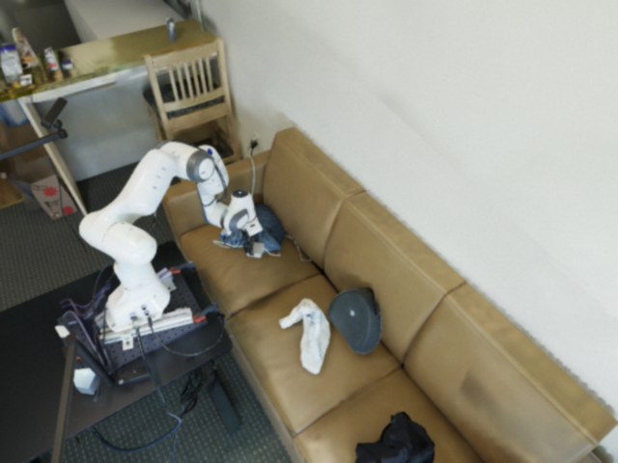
What is the true 3D distance from the wooden chair at x=195, y=96 to the white container at x=14, y=73? Give it in feet. Digits only.
Answer:
3.1
Depth-wise, the wooden chair at x=195, y=96 or the off-white cloth at x=312, y=367: which comes first?
Answer:
off-white cloth
What's the distance from my viewpoint to the white container at x=14, y=73? Give it in feet. Digits only.
Answer:
7.3
